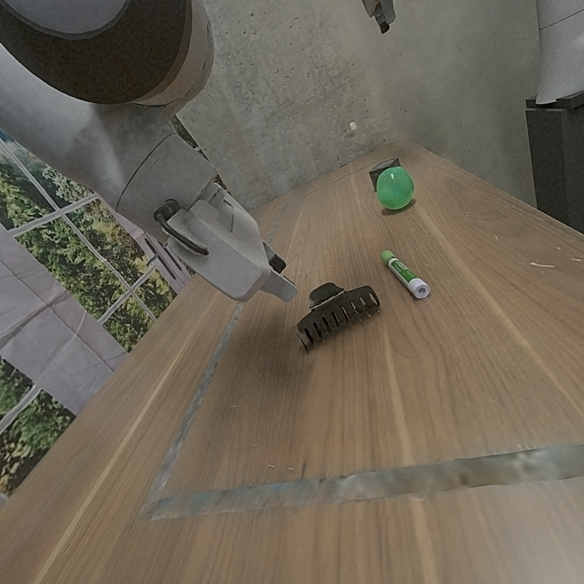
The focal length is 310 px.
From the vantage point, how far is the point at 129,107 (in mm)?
238

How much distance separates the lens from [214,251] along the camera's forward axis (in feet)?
0.711

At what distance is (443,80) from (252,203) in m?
0.867

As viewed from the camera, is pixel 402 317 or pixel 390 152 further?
pixel 390 152

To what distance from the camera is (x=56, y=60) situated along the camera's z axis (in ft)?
0.473

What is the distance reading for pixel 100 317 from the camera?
1.992 ft

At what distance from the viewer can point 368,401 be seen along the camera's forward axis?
10.68 inches

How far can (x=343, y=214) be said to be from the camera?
29.33 inches

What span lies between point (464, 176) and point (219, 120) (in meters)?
1.043

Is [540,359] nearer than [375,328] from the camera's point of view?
Yes

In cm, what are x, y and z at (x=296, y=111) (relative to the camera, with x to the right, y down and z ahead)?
(1.9, -71.2, 121.3)

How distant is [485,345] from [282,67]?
4.159 feet

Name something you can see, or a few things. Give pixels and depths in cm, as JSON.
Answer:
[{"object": "green ball", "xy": [401, 183], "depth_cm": 56.2}, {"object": "green marker", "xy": [409, 282], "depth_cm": 36.0}]

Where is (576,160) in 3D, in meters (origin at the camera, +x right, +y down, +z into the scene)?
(0.633, -0.293, 0.684)

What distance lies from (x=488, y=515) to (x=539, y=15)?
2.998 feet

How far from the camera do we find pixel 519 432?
19.9 cm

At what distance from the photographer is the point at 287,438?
279mm

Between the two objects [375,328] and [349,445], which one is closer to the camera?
[349,445]
